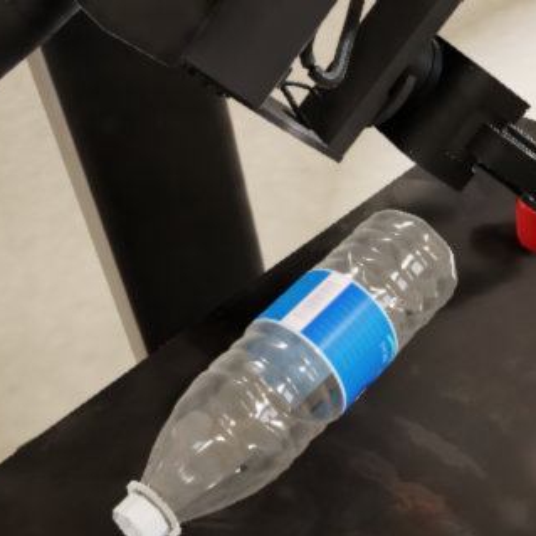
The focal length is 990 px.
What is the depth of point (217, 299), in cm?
103.6
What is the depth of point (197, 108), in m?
0.904
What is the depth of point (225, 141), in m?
0.936
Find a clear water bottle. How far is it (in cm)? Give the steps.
Location: (328, 313)
Opposite edges: (237, 340), (325, 428)
Size in pixels = sqrt((325 - 237)**2 + (428 - 340)**2) = 124 px
Actual size ~ 5.9 cm
Depth = focal length * actual size / size in pixels = 990 * 5.9 / 124 = 47.1 cm
